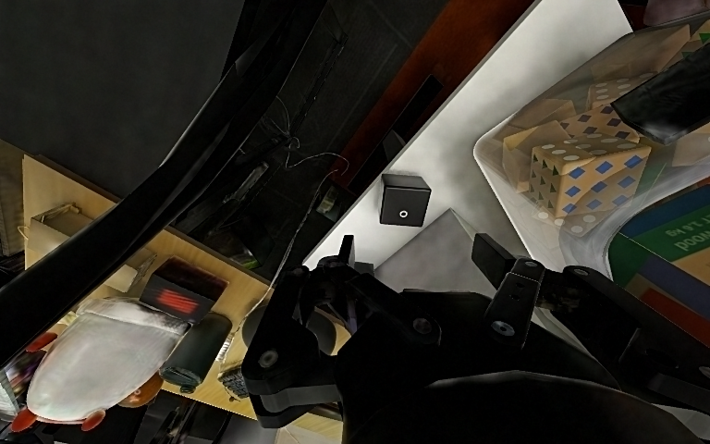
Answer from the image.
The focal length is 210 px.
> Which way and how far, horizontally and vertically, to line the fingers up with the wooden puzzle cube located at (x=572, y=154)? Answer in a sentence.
The planar move that aligns the end effector with the wooden puzzle cube located at (x=572, y=154) is 145 mm to the right and 60 mm up.
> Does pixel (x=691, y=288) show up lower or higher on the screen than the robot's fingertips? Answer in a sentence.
In the 2D image, pixel (x=691, y=288) appears lower than the robot's fingertips.
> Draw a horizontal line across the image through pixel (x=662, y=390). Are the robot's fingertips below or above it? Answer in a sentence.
In the image, the robot's fingertips are above pixel (x=662, y=390).
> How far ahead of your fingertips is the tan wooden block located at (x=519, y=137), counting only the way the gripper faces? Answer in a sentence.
Along the gripper's pointing direction, the tan wooden block located at (x=519, y=137) lies ahead of the fingertips by 145 mm.
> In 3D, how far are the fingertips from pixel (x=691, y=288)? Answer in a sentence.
The gap from the gripper tips to pixel (x=691, y=288) is around 274 mm.
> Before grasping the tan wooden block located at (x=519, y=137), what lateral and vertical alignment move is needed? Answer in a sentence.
Getting the TCP in line with the tan wooden block located at (x=519, y=137) takes 153 mm to the right and 74 mm up.
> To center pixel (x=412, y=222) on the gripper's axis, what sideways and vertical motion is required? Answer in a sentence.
The in-plane displacement from the gripper axis to pixel (x=412, y=222) amounts to 44 mm to the right and 64 mm down.
